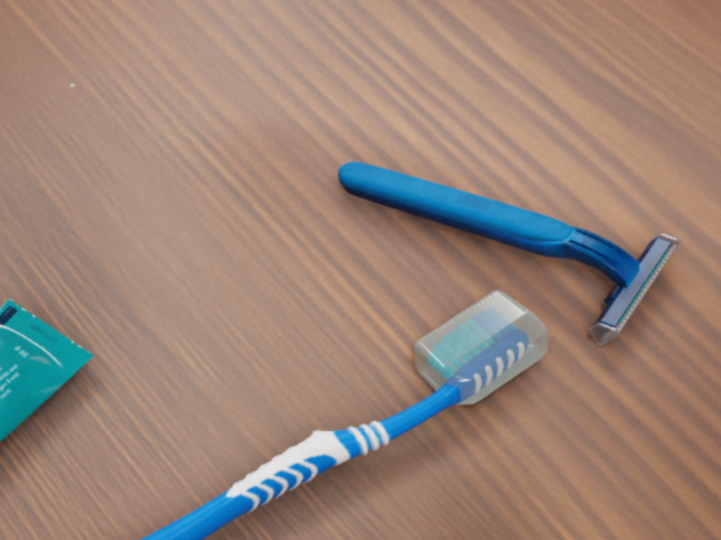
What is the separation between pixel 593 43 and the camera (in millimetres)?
613

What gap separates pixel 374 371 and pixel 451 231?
0.063 meters

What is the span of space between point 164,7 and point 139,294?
0.469ft

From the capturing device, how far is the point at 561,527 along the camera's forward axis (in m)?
0.479

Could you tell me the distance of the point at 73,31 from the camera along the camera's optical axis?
635 millimetres

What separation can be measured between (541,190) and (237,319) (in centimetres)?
11.2

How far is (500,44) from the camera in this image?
61.6 centimetres

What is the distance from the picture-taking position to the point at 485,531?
1.572ft

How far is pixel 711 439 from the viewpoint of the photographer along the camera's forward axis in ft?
1.626

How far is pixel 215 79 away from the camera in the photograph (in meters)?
0.612

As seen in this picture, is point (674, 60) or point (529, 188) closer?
point (529, 188)

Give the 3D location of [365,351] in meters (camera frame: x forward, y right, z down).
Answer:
(0.525, 0.002, 0.025)

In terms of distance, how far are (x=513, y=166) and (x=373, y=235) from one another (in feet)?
0.184

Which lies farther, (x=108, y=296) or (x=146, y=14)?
(x=146, y=14)

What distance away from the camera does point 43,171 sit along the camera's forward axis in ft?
1.924

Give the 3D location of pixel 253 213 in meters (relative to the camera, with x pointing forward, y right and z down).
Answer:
(0.567, -0.036, -0.019)

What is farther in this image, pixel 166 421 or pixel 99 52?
pixel 99 52

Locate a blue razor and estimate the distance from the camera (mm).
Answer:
(530, 234), 530 mm
